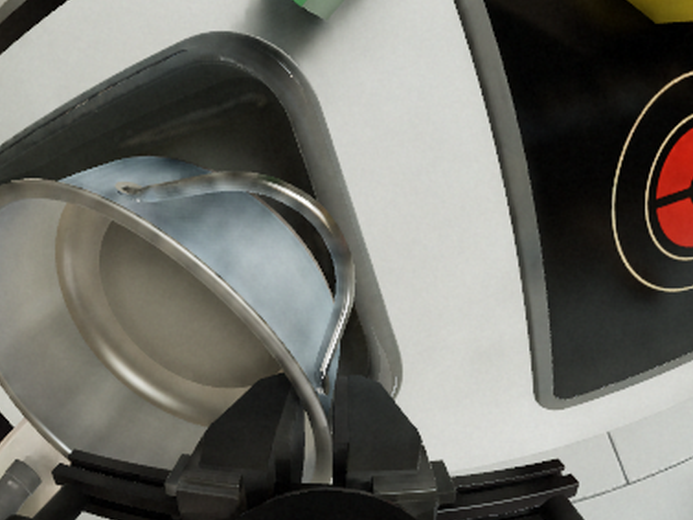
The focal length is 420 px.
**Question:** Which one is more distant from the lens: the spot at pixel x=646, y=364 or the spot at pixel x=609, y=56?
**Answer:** That would be the spot at pixel x=646, y=364.

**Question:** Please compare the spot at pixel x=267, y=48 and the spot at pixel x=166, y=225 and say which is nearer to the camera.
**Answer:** Closer: the spot at pixel x=166, y=225

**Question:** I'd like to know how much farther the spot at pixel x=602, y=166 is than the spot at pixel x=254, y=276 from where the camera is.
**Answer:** The gap is 3.8 cm.

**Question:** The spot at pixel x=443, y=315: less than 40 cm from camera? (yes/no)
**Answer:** yes

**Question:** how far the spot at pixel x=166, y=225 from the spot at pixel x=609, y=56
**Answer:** Around 13.8 cm.

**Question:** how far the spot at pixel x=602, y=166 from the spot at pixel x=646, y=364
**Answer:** ~10.4 cm

